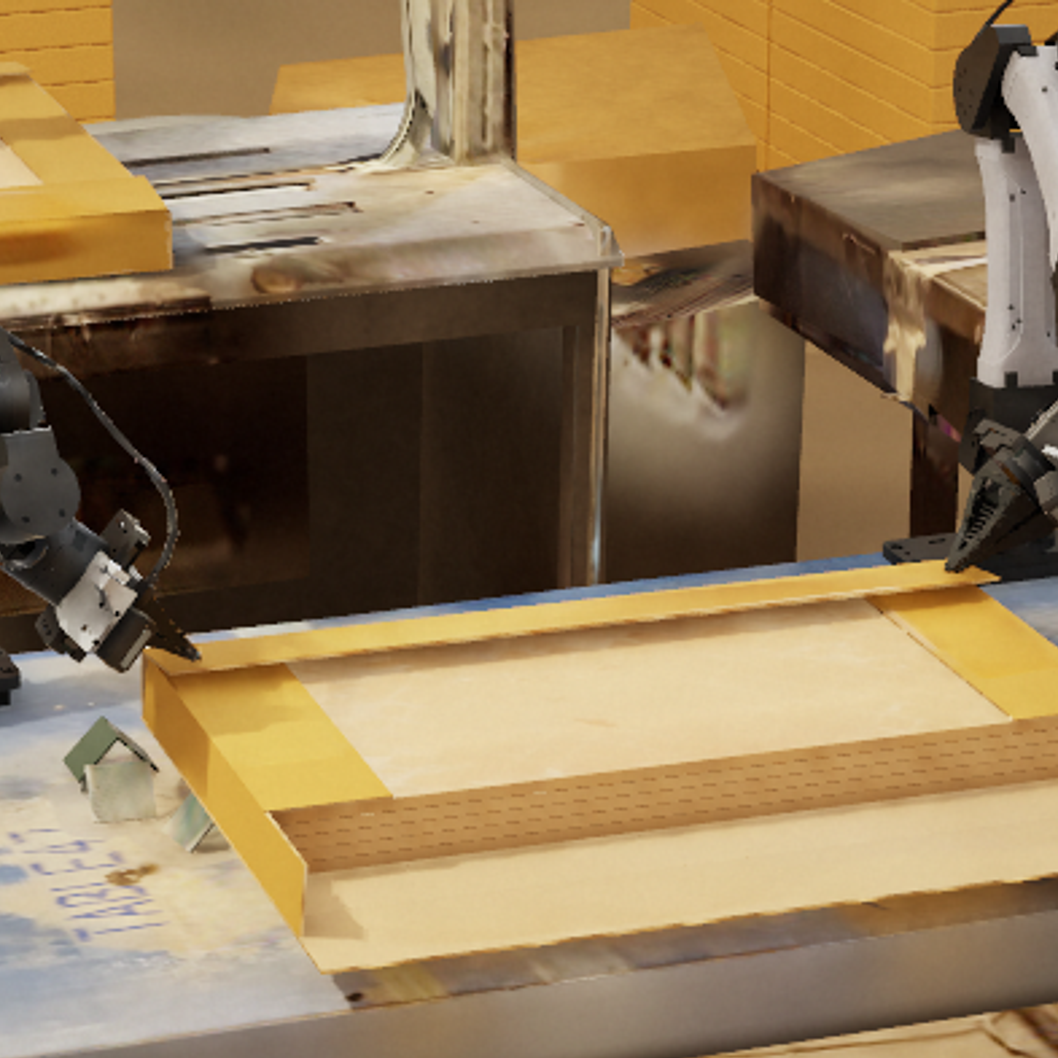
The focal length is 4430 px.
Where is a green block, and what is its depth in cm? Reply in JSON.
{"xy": [117, 800], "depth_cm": 307.7}
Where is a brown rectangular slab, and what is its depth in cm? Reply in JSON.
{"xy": [512, 830], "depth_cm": 293.1}
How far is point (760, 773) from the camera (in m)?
2.974
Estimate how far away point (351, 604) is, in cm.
466.1
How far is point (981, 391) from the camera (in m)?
3.486
